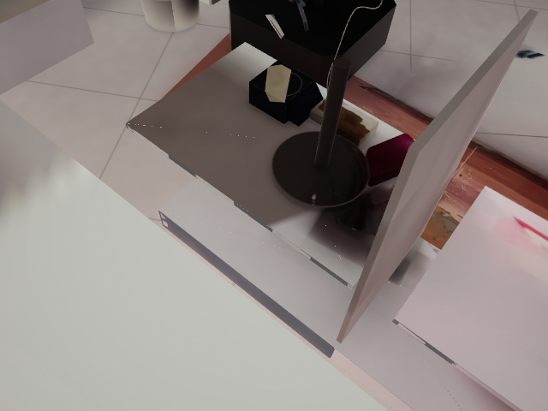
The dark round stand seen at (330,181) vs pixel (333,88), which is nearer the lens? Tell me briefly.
It's pixel (333,88).

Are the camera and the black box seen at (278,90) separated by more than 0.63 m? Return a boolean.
True

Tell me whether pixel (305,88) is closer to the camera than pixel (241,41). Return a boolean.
True

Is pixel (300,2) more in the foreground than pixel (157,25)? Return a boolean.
True

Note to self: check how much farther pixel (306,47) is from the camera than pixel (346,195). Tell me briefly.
I'd say 0.79 m.

